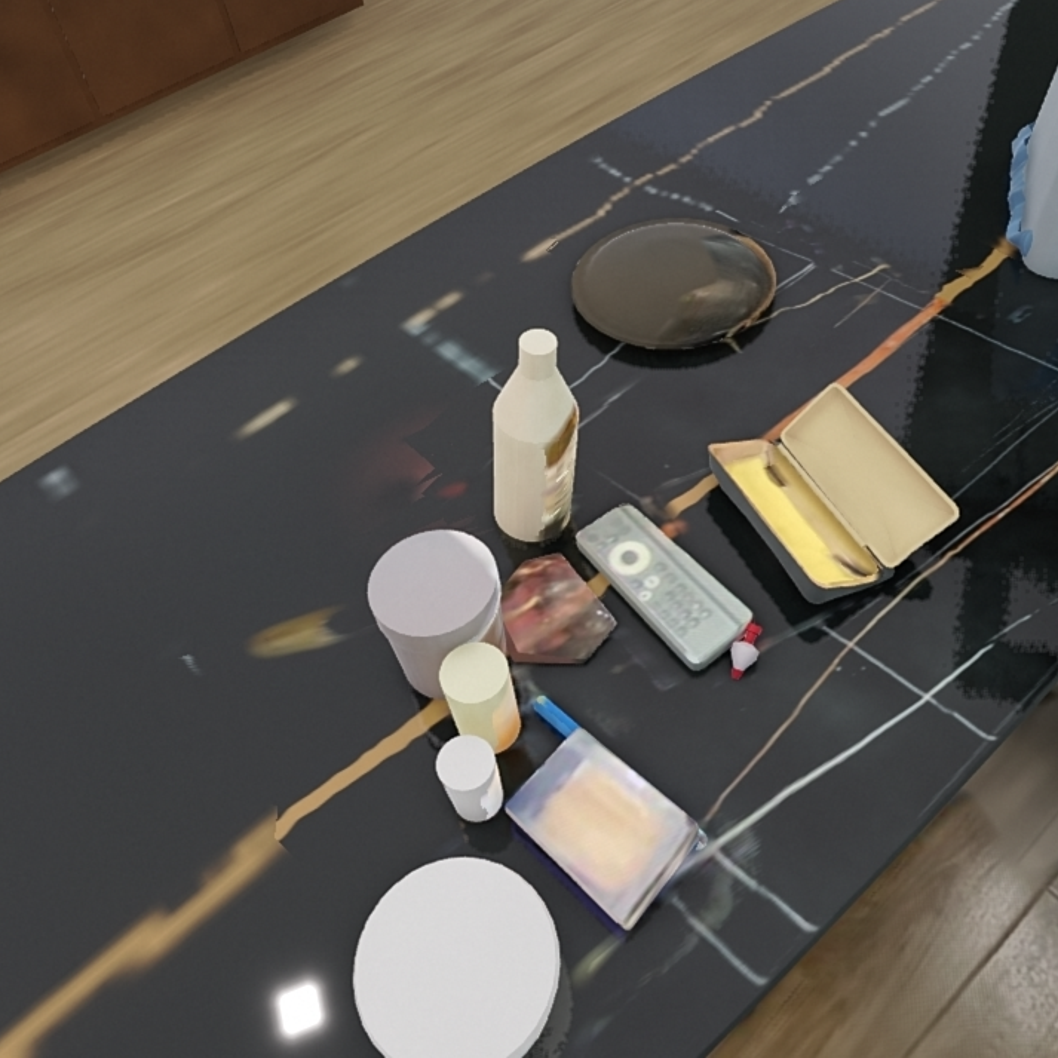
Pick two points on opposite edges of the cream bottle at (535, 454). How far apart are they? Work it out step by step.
Physical size ≈ 6.3 cm
Edges: (494, 454), (575, 454)
Size in the image = 575 − 494 = 81 px
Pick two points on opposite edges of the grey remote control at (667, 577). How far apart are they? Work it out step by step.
Physical size ≈ 6.2 cm
Edges: (635, 610), (689, 556)
Size in the image = √((689 − 635)² + (610 − 556)²) = 76 px
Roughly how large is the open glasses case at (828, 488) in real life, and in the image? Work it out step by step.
Physical size ≈ 13.0 cm
Edges: (764, 538), (893, 440)
Size in the image = √((893 − 764)² + (538 − 440)²) = 162 px
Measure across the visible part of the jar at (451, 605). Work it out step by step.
Physical size ≈ 8.5 cm
Edges: (389, 639), (498, 580)
Size in the image = √((498 − 389)² + (639 − 580)²) = 124 px
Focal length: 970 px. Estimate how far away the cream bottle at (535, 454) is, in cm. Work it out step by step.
Distance from the camera = focal length × physical size / size in the image = 970 × 6.3 / 81 = 75.4 cm
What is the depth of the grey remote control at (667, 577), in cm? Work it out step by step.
Distance from the camera = focal length × physical size / size in the image = 970 × 6.2 / 76 = 79.1 cm
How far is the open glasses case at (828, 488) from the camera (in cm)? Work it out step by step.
Distance from the camera = focal length × physical size / size in the image = 970 × 13.0 / 162 = 77.8 cm
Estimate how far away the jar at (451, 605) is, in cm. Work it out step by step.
Distance from the camera = focal length × physical size / size in the image = 970 × 8.5 / 124 = 66.5 cm
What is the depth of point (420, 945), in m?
0.56
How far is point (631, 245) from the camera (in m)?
1.01
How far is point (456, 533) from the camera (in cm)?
70.1
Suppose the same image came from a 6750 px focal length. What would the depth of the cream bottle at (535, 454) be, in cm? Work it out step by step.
Distance from the camera = focal length × physical size / size in the image = 6750 × 6.3 / 81 = 525.0 cm
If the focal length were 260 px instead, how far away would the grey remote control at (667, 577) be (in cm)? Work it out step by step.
Distance from the camera = focal length × physical size / size in the image = 260 × 6.2 / 76 = 21.2 cm
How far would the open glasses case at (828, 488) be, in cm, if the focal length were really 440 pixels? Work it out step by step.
Distance from the camera = focal length × physical size / size in the image = 440 × 13.0 / 162 = 35.3 cm
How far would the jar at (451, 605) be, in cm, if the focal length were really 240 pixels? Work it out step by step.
Distance from the camera = focal length × physical size / size in the image = 240 × 8.5 / 124 = 16.5 cm
